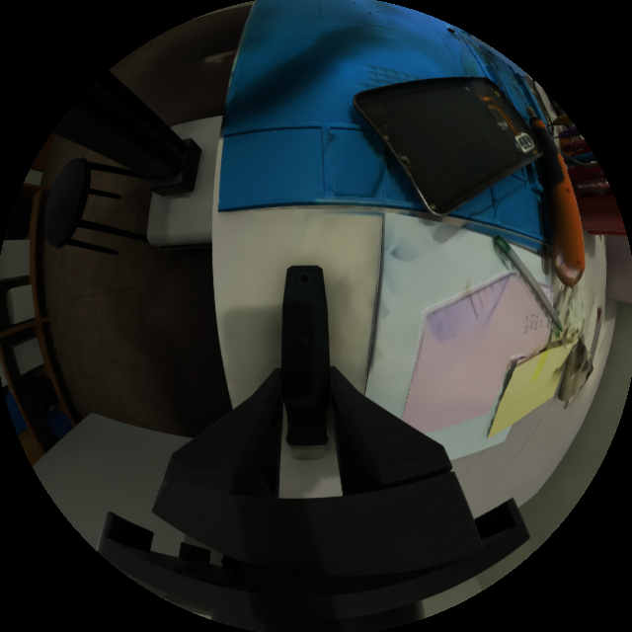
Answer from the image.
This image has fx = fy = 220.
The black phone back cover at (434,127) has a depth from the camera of eighty-four millimetres.
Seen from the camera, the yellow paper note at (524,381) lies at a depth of one hundred twenty-nine millimetres.
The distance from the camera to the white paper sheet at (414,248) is one hundred five millimetres.
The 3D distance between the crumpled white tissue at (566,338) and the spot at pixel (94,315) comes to one thousand five hundred eighty-six millimetres.
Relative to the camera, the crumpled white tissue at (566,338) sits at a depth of one hundred twenty-one millimetres.
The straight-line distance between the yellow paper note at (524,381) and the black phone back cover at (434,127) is two hundred twelve millimetres.
